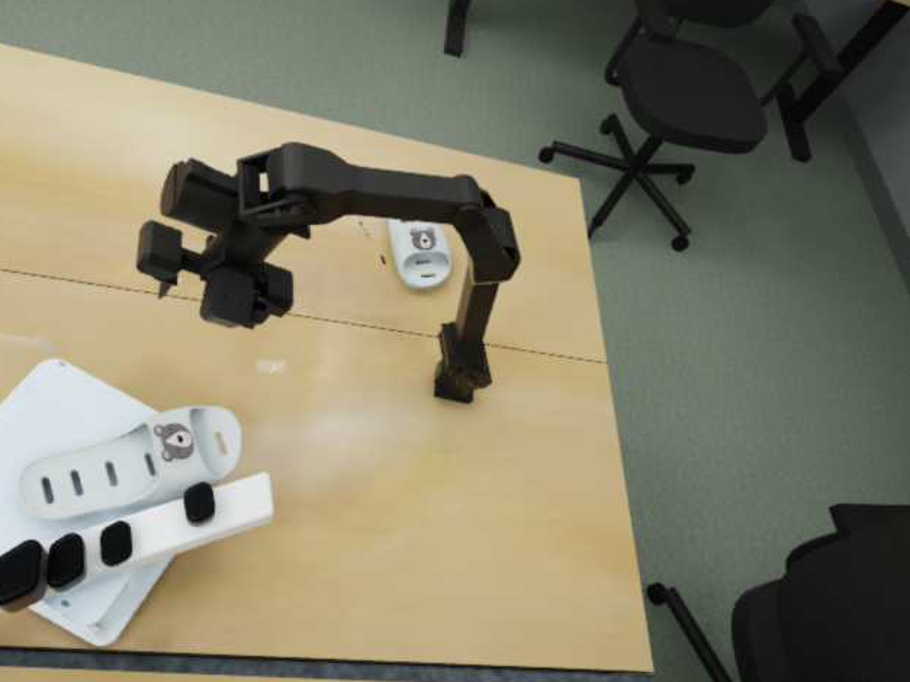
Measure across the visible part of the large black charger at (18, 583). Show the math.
Real size ≈ 6.5 cm
Endpoints: (18, 545), (18, 610)
Size in pixels = 610 - 545 = 65 px
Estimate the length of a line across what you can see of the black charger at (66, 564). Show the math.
Real size ≈ 5.5 cm
Endpoints: (66, 534), (66, 590)
Size in pixels = 590 - 534 = 56 px
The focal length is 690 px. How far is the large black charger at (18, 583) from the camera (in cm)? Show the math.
Depth = focal length * real size / size in pixels = 690 * 6.5 / 65 = 69.0 cm
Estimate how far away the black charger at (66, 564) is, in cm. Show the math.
Depth = focal length * real size / size in pixels = 690 * 5.5 / 56 = 67.8 cm
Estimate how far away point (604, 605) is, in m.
1.047
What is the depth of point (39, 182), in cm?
115.2
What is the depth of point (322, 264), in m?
1.216
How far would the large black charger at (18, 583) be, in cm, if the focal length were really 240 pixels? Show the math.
Depth = focal length * real size / size in pixels = 240 * 6.5 / 65 = 24.0 cm
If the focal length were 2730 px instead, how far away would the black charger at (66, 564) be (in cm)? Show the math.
Depth = focal length * real size / size in pixels = 2730 * 5.5 / 56 = 268.1 cm
